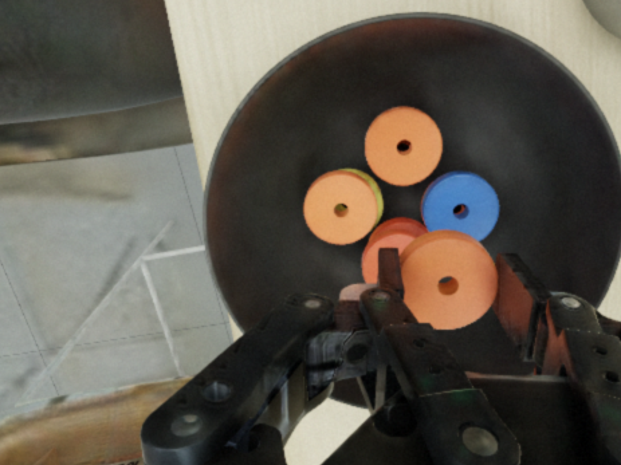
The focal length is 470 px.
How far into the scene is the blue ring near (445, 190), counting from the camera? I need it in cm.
22.2 centimeters
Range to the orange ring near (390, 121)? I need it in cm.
21.3 centimeters
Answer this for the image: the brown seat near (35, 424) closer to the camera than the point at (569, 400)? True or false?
false
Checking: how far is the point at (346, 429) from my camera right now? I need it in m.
0.302 meters
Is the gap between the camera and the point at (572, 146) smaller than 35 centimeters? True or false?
true
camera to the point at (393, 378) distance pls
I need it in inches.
4.0 inches
